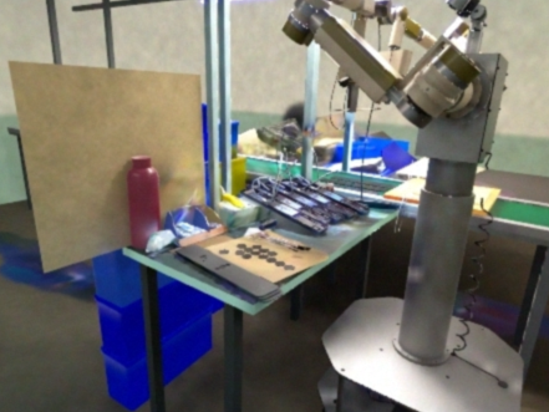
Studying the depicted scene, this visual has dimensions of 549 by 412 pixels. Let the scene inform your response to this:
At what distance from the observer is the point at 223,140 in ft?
4.590

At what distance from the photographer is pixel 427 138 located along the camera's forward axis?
102.0 cm

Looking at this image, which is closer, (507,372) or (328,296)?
(507,372)

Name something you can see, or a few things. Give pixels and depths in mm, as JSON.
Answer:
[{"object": "red flask", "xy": [146, 188], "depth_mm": 1118}, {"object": "black housing", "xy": [260, 196], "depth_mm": 1496}]

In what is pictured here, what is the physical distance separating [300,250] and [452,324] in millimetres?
751

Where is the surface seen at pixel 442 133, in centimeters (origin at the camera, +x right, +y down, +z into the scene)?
(45.1, -19.3, 99.5)

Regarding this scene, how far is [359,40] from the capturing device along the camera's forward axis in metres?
0.809

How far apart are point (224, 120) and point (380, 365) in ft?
3.277

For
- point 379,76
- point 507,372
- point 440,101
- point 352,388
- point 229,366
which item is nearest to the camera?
point 440,101

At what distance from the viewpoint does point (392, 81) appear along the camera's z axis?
77.4 cm

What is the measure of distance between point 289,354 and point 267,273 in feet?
3.209

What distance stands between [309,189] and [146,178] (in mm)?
743

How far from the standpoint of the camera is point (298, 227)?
4.587 ft

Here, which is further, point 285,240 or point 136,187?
point 285,240

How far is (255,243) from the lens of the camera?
48.46 inches

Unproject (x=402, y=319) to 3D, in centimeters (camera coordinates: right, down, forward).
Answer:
(44.0, 39.0, 128.1)

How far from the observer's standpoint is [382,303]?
158.9 centimetres

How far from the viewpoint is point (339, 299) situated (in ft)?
7.626
